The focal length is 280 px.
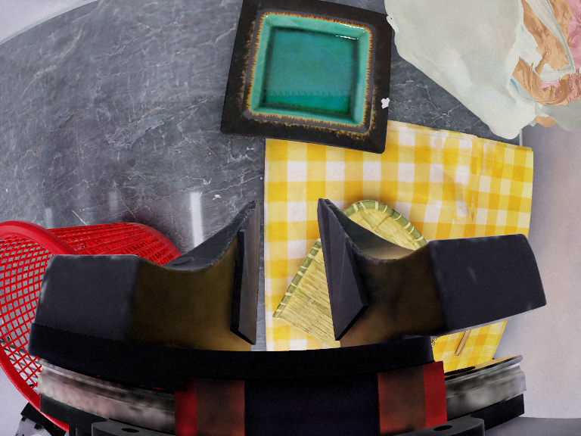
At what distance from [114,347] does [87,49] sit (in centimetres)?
51.7

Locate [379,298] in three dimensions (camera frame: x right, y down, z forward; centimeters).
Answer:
(1.9, 1.8, 5.8)

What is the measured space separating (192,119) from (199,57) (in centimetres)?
9.0

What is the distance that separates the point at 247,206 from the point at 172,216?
0.276 meters

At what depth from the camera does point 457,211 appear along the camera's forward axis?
37.7 cm

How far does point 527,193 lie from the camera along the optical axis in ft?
1.201

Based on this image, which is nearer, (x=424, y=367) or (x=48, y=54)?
(x=424, y=367)

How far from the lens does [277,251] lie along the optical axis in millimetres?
379

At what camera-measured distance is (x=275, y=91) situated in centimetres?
34.3

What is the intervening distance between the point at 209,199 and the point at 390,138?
25.8 cm

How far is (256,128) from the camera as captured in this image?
332 millimetres

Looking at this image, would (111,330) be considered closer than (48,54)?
Yes

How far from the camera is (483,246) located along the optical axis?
0.034m

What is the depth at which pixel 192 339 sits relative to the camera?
54 millimetres

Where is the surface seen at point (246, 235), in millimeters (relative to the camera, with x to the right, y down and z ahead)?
(-17, 6, 106)

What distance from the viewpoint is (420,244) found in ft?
1.166

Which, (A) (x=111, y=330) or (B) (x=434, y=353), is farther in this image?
(B) (x=434, y=353)

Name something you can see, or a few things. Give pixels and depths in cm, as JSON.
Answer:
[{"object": "red trash bin", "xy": [121, 233], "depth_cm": 27.4}, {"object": "trash bag", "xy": [473, 34], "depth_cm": 19.9}, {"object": "square plate", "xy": [322, 45], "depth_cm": 33.3}]
